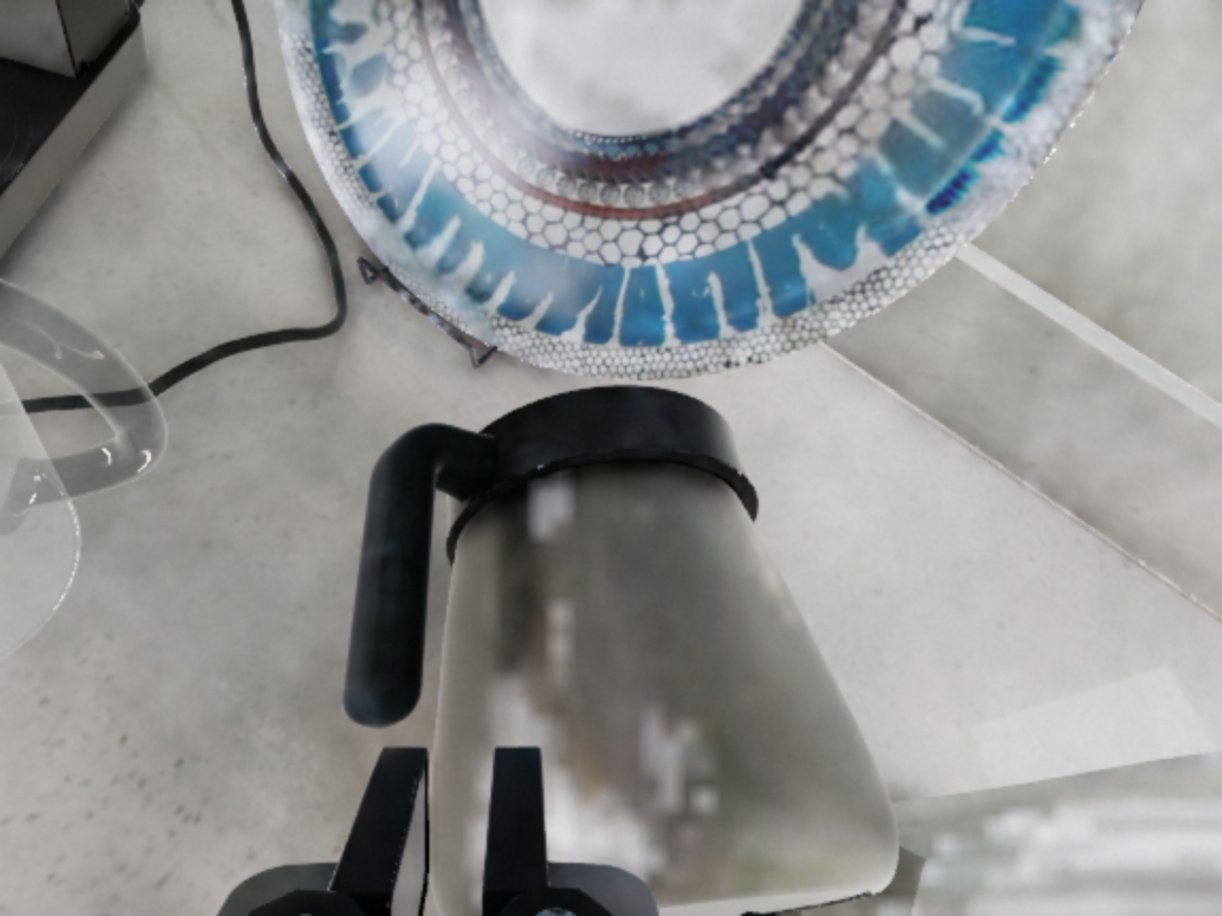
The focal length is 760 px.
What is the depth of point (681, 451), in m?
0.278
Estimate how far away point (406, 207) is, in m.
0.464
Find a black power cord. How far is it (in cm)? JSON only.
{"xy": [287, 336], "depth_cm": 37.5}
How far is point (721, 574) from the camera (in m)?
0.249
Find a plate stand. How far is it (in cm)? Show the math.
Position in the image: (434, 319)
Opposite edges: (357, 262), (488, 360)
Size in pixels = sqrt((488 - 357)**2 + (360 - 262)**2) = 164 px
True size ~ 9.4 cm
Distance from the camera = focal length * true size / size in pixels = 760 * 9.4 / 164 = 43.6 cm
